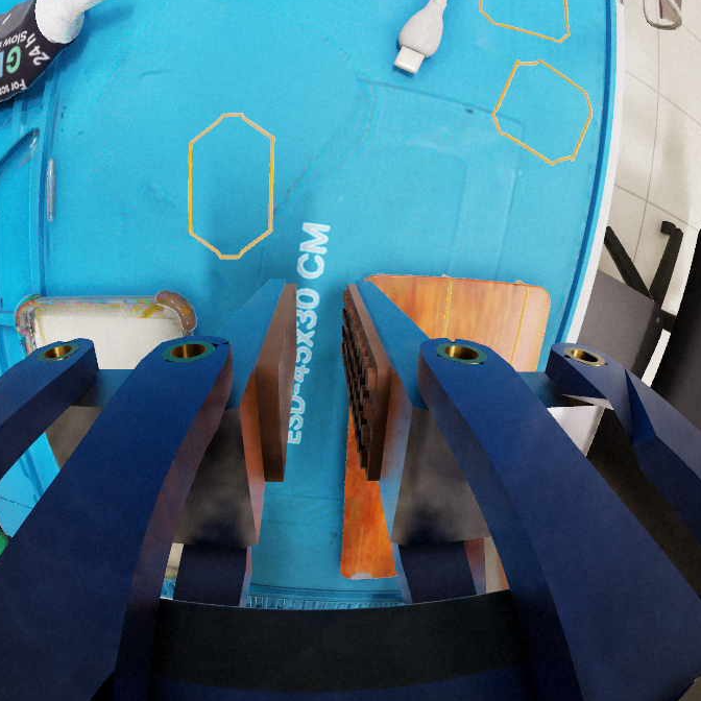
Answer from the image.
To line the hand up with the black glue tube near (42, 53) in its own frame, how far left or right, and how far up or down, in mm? 96 left, 100 up
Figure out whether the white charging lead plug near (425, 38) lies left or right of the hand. right
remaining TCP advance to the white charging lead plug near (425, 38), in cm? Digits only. 2.9
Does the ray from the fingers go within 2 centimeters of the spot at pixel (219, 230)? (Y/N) N
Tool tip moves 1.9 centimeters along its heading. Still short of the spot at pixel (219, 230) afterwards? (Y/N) Y
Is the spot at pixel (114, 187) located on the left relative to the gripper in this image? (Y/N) Y
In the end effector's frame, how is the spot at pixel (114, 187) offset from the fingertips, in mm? 75 left, 44 up, 38 forward
